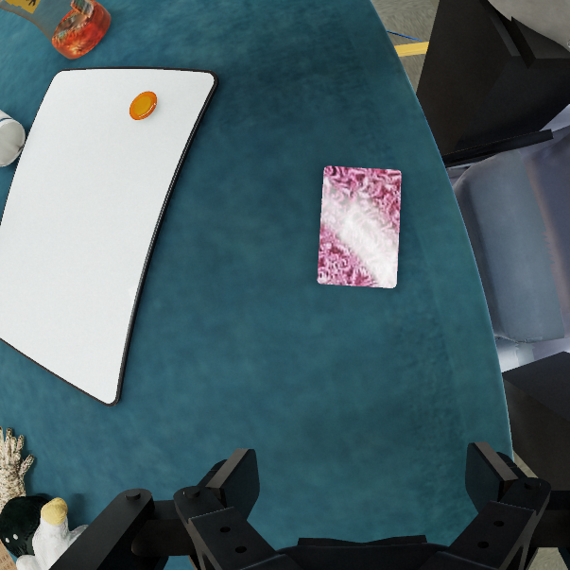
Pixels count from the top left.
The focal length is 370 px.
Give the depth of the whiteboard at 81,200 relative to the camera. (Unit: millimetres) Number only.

304

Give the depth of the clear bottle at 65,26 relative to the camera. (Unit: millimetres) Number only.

274

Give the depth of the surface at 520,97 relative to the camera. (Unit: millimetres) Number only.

314

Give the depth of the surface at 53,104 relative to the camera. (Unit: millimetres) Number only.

322

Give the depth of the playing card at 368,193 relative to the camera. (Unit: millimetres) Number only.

255

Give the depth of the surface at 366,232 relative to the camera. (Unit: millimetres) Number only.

254

